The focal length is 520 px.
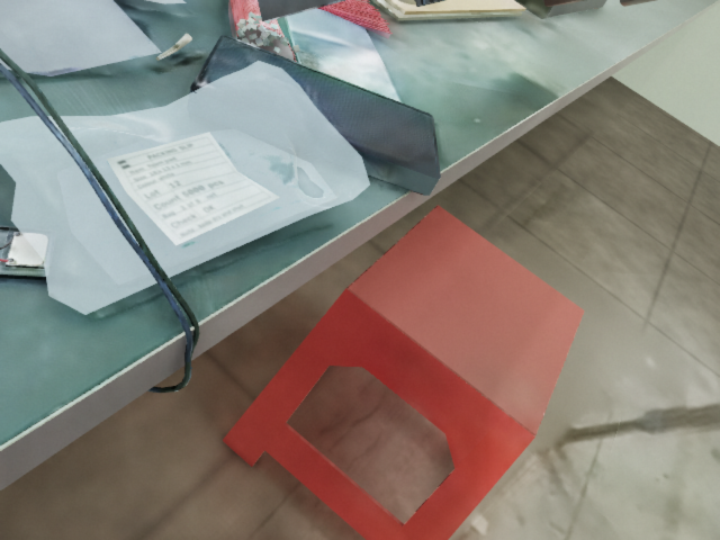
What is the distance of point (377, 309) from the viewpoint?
26.70 inches

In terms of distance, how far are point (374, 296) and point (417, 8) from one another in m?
0.345

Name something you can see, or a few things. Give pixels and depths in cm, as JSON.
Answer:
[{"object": "red stool", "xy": [456, 359], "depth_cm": 67.1}, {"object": "beige rectangular slab", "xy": [426, 17], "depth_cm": 58.1}, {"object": "cable", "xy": [162, 275], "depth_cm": 20.3}]

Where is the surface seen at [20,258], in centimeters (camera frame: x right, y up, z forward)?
(-12.9, 0.4, 19.9)

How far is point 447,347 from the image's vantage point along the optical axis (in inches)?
26.76

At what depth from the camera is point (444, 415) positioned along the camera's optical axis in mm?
689

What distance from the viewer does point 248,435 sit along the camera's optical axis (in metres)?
0.913

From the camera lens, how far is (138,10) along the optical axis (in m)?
0.366

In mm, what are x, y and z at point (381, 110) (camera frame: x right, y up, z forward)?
(15, 111, 364)

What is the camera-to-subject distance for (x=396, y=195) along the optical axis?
33.0cm

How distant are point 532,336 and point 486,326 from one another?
0.077 m

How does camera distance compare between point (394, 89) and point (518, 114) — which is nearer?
point (394, 89)

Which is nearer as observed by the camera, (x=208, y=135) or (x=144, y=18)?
(x=208, y=135)

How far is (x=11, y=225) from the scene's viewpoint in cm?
21.3

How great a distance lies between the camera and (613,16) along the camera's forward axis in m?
1.029

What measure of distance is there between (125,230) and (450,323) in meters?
0.564

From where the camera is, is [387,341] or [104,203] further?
[387,341]

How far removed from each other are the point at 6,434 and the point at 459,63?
1.635 ft
